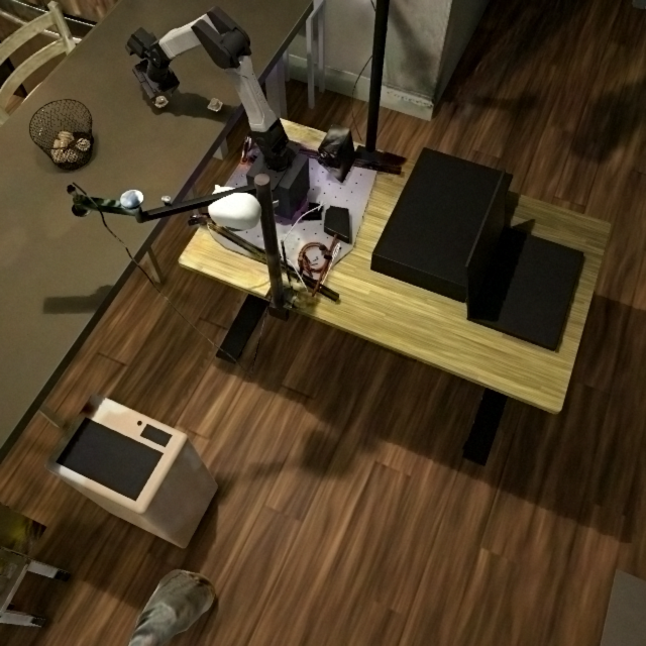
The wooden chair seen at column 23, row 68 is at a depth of 7 feet.
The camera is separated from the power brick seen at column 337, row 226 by 6 feet.
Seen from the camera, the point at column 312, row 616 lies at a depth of 7 feet.
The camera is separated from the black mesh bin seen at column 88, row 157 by 6 feet.
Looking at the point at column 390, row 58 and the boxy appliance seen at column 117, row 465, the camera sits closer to the boxy appliance seen at column 117, row 465.
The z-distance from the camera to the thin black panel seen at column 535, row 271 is 6 feet.
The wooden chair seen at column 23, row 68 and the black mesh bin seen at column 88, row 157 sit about 2 feet from each other.
